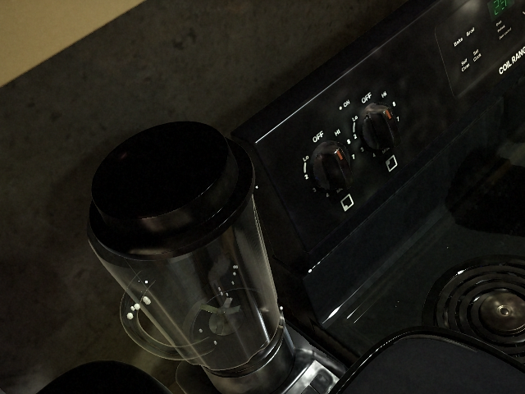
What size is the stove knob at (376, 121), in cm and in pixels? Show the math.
True span ≈ 4.9 cm
Edges: (371, 103), (383, 147)
Apparent span = √((383 − 371)² + (147 − 103)²) = 46 px
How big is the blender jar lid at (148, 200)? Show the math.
True span ≈ 14.6 cm
Edges: (91, 229), (246, 151)
Apparent span = √((246 − 91)² + (229 − 151)²) = 174 px
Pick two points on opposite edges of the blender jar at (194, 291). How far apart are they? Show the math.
True span ≈ 14.3 cm
Edges: (120, 302), (273, 281)
Apparent span = √((273 − 120)² + (302 − 281)²) = 154 px
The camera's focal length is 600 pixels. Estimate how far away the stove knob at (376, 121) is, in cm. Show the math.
Distance from the camera = focal length × true span ÷ apparent span = 600 × 4.9 ÷ 46 = 63.9 cm
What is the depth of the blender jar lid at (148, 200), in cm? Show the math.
Distance from the camera = focal length × true span ÷ apparent span = 600 × 14.6 ÷ 174 = 50.3 cm
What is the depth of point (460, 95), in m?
0.706
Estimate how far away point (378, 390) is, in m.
0.369
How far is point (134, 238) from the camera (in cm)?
47.0
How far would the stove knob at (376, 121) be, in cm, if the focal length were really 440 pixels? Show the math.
Distance from the camera = focal length × true span ÷ apparent span = 440 × 4.9 ÷ 46 = 46.9 cm
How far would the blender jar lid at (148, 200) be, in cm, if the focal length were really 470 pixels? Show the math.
Distance from the camera = focal length × true span ÷ apparent span = 470 × 14.6 ÷ 174 = 39.4 cm
